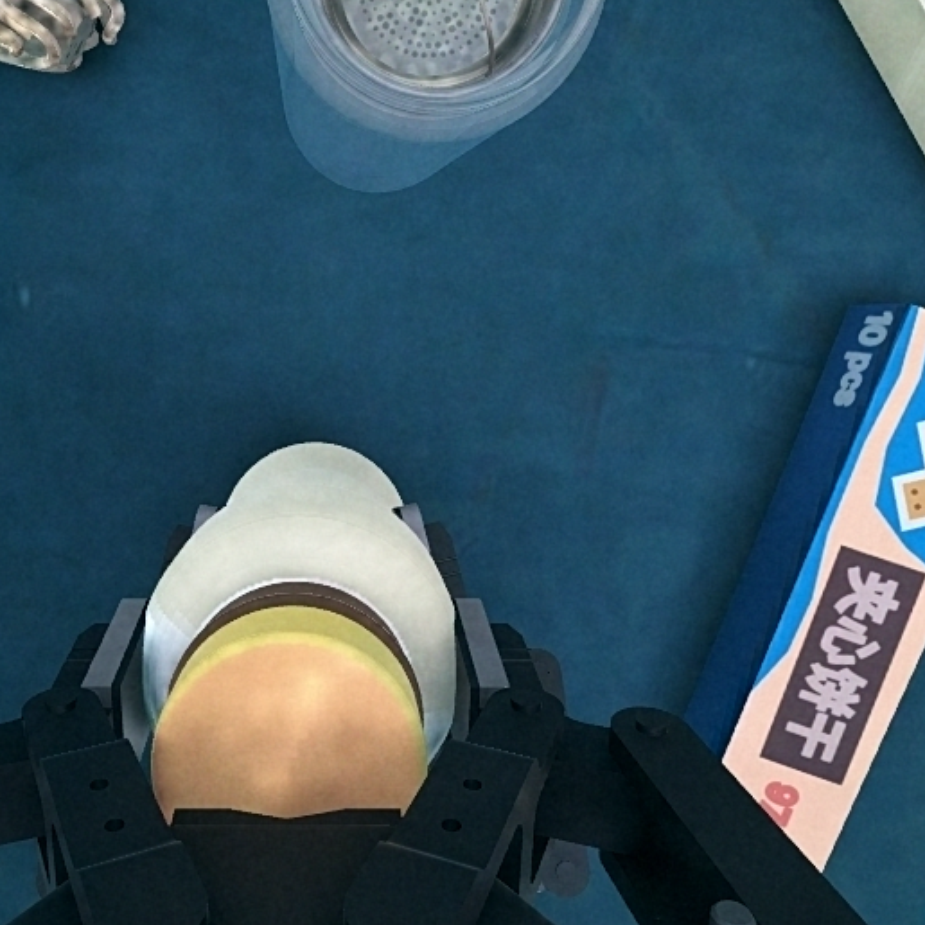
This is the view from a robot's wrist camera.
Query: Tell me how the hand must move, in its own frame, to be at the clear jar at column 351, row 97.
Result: 0.010 metres to the right; 0.106 metres up; 0.024 metres forward
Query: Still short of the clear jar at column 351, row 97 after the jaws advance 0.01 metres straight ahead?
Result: yes
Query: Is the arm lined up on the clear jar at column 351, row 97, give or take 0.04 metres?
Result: no
